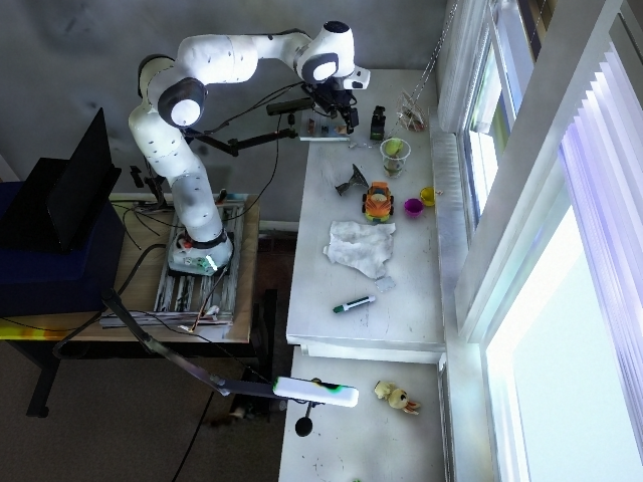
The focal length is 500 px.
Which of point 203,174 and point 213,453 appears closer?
point 203,174

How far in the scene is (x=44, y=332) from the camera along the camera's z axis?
1597 millimetres

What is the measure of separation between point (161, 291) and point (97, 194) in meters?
0.371

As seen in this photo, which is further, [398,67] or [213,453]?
[213,453]

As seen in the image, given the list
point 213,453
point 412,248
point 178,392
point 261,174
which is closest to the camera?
point 412,248

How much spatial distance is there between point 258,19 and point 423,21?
60.8cm

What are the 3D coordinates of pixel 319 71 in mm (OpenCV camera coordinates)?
(-4, -451, 1319)

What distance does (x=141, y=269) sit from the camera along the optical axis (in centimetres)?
173.1

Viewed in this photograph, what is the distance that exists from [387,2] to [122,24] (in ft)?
3.315

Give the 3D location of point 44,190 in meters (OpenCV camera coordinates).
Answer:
(-0.896, -0.164, 1.602)

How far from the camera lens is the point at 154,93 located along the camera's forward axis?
1.127 m

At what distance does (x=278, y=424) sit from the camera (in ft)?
7.360

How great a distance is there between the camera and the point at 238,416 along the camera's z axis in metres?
2.268

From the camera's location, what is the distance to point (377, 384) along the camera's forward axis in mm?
1414

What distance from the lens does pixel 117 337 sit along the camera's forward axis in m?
1.587

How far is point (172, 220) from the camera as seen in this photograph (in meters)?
1.856

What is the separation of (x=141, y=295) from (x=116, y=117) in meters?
1.032
